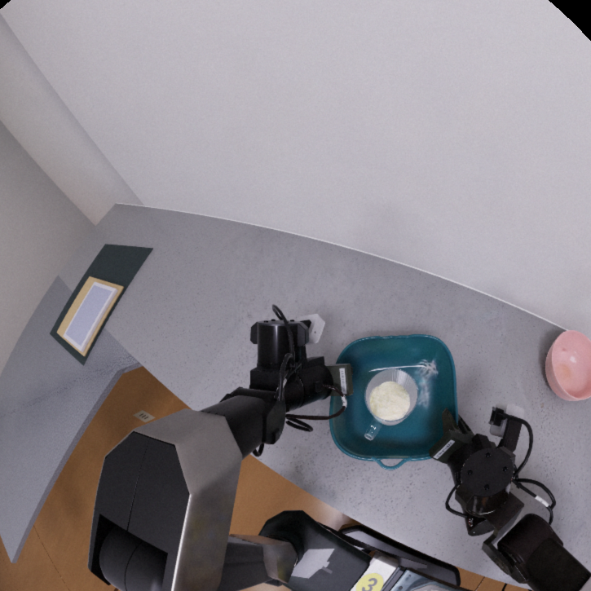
Let me know whether the pink bowl at (571, 352) is farther from the camera than 0.3 m.

yes

Let me know whether the point at (92, 299) is farther from the camera than 1.4 m.

no

Let me know whether the point at (97, 112) is farther from the camera than 0.52 m.

yes

Let me know whether the dark mat at (119, 264) is farther from the camera than 2 m.

no

Let me know whether the tan rectangular slab at (63, 327) is farther from the camera than 2 m.

no

Let me know whether the clear cup at (373, 381) is farther from the camera than 0.2 m.

yes

